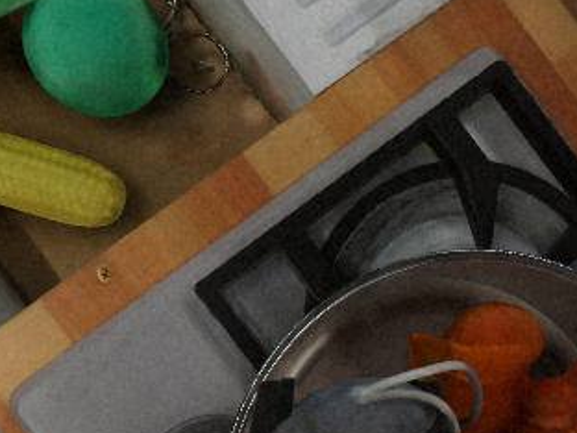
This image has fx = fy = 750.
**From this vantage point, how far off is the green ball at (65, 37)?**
327 millimeters

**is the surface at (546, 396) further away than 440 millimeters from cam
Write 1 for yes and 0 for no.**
0

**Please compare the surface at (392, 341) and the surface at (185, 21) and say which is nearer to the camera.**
the surface at (392, 341)

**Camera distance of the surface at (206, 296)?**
253 millimeters

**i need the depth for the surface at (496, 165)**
262 millimeters

